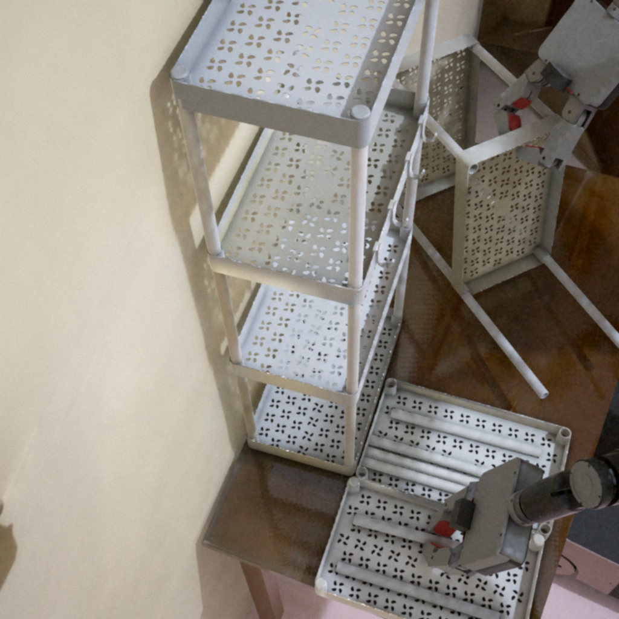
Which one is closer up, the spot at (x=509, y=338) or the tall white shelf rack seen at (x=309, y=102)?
the tall white shelf rack seen at (x=309, y=102)

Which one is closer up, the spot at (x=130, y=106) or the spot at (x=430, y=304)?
the spot at (x=130, y=106)

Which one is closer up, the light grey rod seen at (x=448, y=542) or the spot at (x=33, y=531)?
the spot at (x=33, y=531)

